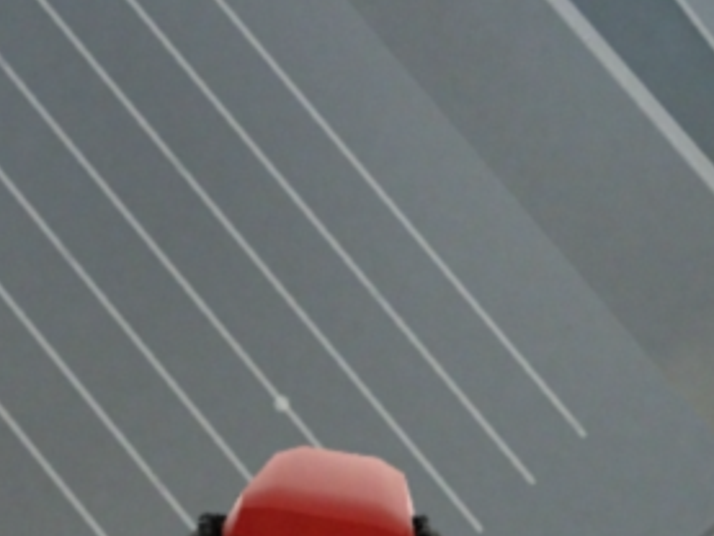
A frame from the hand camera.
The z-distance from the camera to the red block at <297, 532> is 7.7 cm.
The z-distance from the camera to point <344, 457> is 10.5 cm.
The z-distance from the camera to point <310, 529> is 7.8 cm.
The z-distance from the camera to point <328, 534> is 7.7 cm.
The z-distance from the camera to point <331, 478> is 9.0 cm.
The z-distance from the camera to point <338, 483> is 8.8 cm.
